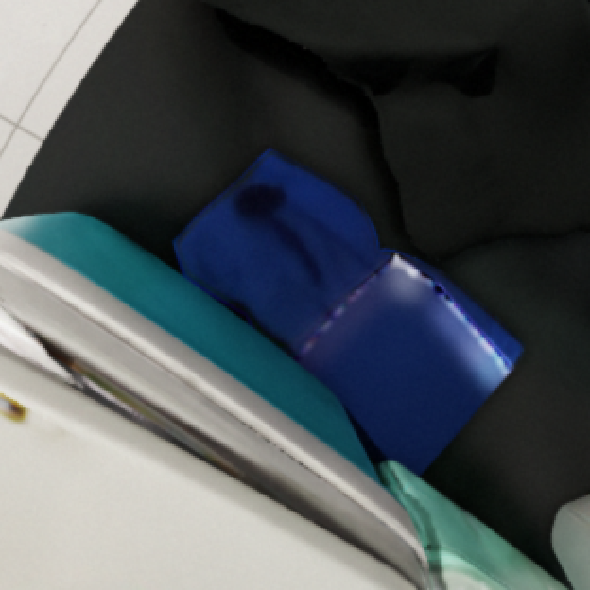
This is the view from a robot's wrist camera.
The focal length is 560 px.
The blue rectangular sheet at (375, 322) sits 324 millimeters from the camera.
Measured in 3D, the distance from the surface at (479, 556) to the blue rectangular sheet at (375, 322) is 146 millimeters.
The surface at (570, 534) and the surface at (82, 356) are 360 millimeters apart.
The camera's distance to the surface at (570, 534) comes out to 346 millimeters.
